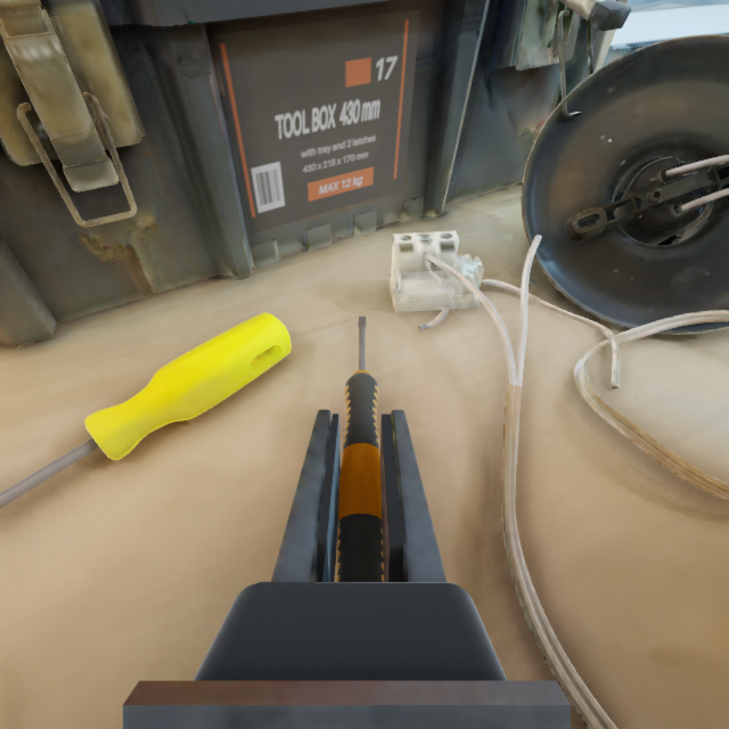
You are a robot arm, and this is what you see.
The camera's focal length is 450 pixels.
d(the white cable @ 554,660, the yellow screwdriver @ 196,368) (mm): 151
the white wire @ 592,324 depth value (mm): 227
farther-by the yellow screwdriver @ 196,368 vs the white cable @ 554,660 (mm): 62
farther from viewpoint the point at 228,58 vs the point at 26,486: point at 228,58
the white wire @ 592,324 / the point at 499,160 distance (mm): 146
